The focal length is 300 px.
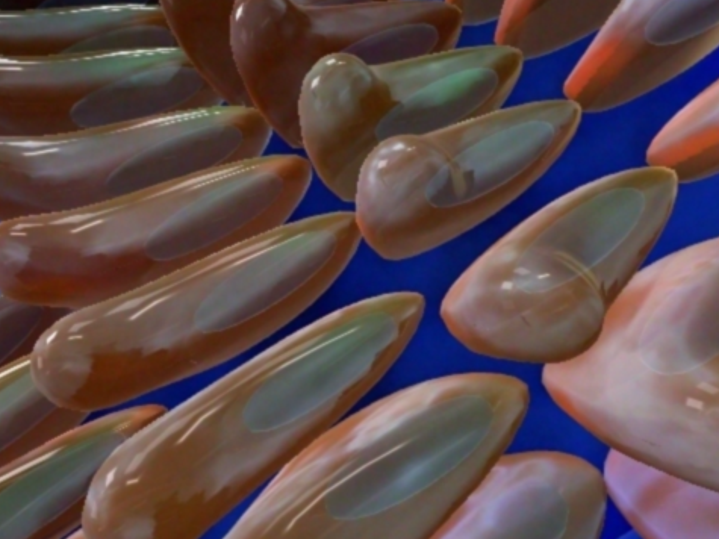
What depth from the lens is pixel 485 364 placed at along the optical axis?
0.360ft

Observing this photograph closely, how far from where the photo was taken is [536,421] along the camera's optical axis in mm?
106

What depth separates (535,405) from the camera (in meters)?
0.107

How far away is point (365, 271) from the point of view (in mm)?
116

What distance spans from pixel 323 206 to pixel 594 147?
0.106m

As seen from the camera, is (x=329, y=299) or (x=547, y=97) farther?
(x=547, y=97)

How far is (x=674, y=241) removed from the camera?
121 millimetres

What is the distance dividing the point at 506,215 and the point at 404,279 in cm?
4.5

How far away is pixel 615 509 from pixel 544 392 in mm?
35

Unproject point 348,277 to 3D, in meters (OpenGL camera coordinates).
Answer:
(-0.006, -0.003, -0.115)

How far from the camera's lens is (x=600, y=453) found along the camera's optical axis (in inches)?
4.13

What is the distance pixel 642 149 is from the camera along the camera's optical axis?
0.423 ft

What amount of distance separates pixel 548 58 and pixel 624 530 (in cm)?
17.0

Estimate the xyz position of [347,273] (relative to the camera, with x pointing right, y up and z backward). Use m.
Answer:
(-0.006, -0.001, -0.115)

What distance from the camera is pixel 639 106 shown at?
0.437ft

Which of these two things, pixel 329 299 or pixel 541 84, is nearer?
pixel 329 299

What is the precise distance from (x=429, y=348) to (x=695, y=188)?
112mm

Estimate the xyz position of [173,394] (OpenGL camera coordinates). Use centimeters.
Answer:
(-7.0, -4.7, -10.3)

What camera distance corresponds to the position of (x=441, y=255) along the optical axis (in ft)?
0.386

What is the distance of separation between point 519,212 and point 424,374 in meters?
0.070
